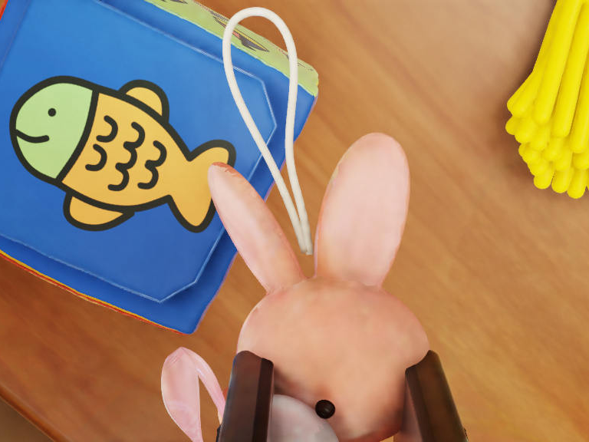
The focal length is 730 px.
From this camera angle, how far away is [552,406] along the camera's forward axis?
290 millimetres

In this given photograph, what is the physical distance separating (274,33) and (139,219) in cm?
10.3

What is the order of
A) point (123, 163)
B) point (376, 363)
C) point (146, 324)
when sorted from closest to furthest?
1. point (376, 363)
2. point (123, 163)
3. point (146, 324)

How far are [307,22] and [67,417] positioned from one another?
0.588 feet

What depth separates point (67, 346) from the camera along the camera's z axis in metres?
0.284

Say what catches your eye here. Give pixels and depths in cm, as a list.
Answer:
- pink soft toy (305, 321): 11.8 cm
- yellow toy (567, 114): 23.4 cm

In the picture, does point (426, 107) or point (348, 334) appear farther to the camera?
point (426, 107)

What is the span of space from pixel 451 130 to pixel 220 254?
11.3cm

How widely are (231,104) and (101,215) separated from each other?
42mm

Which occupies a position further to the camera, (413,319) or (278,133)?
(278,133)

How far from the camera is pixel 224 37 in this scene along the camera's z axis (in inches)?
5.01

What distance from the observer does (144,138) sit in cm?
17.2

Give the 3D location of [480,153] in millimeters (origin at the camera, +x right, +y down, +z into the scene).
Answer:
(67, -24, 263)

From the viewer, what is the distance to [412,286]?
277 millimetres

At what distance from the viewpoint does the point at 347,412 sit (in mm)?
116

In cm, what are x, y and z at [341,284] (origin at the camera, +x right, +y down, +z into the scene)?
(0.8, 1.1, 12.4)

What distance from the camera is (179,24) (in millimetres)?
175

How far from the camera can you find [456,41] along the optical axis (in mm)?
252
